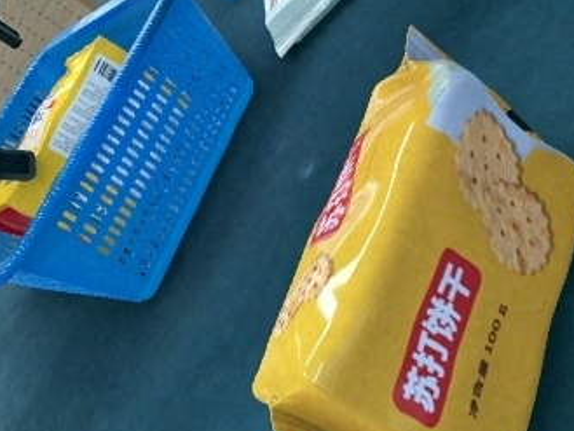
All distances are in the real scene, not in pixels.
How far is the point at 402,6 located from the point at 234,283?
0.677ft

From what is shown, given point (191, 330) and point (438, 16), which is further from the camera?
point (191, 330)

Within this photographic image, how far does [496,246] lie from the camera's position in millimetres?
273

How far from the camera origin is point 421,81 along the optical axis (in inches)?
11.14

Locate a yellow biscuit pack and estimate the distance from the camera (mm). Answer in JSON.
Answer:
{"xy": [372, 341], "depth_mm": 242}

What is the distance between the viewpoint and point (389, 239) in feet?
0.815

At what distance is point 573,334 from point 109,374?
0.372 metres

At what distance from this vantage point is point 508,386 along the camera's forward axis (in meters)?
0.269

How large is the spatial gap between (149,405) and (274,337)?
0.263 metres

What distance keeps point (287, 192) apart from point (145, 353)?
14.7 centimetres

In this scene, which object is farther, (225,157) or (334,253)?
(225,157)

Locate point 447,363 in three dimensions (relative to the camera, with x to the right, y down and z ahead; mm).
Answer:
(51, 47, 252)

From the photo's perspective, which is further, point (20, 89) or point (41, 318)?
point (20, 89)

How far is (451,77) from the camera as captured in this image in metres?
0.269

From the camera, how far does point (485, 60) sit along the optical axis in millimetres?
411

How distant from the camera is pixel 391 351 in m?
0.246

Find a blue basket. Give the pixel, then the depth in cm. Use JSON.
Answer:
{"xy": [44, 264], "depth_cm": 52.0}

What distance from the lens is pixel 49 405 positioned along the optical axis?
62.5 cm

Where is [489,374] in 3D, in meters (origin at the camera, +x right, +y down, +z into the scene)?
(0.067, 0.053, 0.264)
